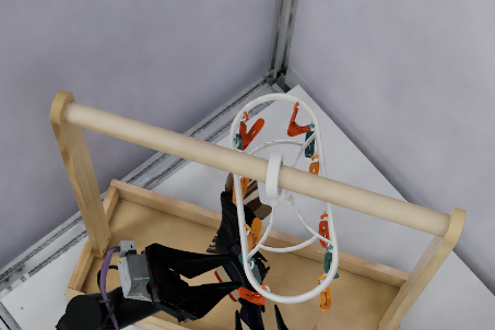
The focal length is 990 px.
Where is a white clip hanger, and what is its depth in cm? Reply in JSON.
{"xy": [328, 263], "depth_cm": 135.2}
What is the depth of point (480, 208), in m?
1.666
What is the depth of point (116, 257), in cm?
182.7
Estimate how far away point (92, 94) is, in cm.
157.6
